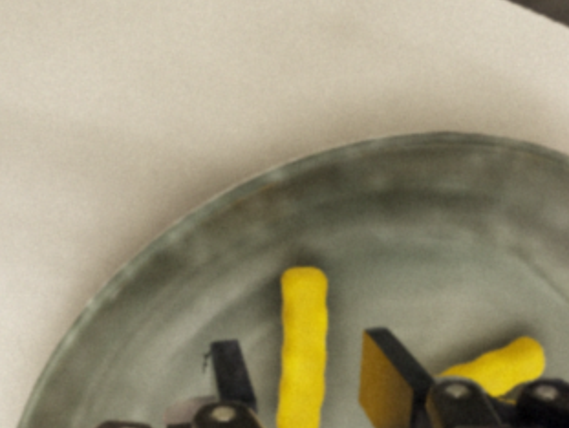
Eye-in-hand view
Can you tell if pixel (529,200) is closer to the camera than pixel (42,403)? (Y/N)

N

From where this photo was taken, how far away is the yellow stick @ (308,315), in inches? Round it.

7 inches

Say how far pixel (200,35) is from the yellow stick @ (308,315). Use inches. Round it.

3 inches

what is distance of pixel (549,368) to the camera
Use inches. Round it.

9 inches

Tell me how far into the scene pixel (436,262) sits, measured from the camera. Use inches. Round it.

8 inches

How far from pixel (529,200) is pixel (216,189), in inches? Round it.

4 inches

Checking: how far is pixel (200,35) from my camera right now, in inches? Round it.

7 inches

